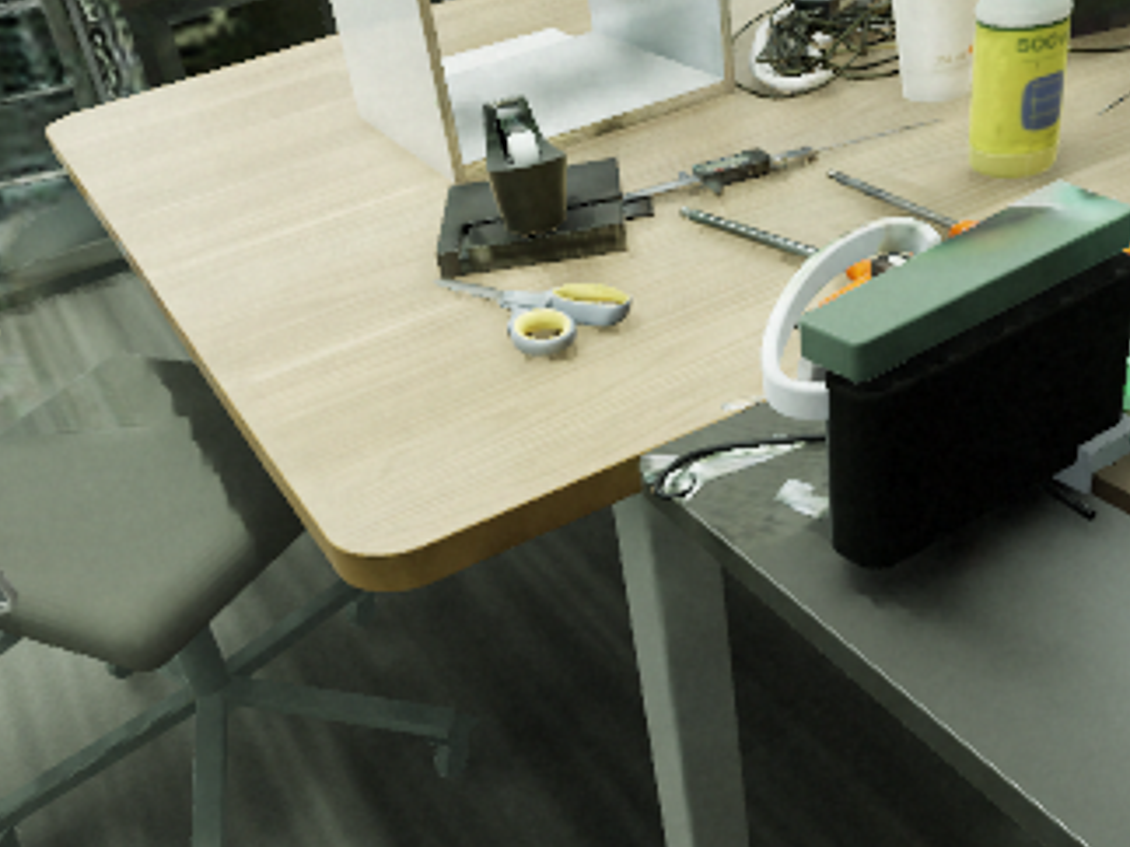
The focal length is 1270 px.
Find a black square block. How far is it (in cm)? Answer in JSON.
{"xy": [592, 229], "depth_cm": 100.7}
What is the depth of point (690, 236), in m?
1.024
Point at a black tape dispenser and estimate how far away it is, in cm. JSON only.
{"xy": [537, 194], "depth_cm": 98.6}
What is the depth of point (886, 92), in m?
1.217
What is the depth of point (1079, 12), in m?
1.238
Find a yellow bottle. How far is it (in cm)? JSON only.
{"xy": [1019, 82], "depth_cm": 96.3}
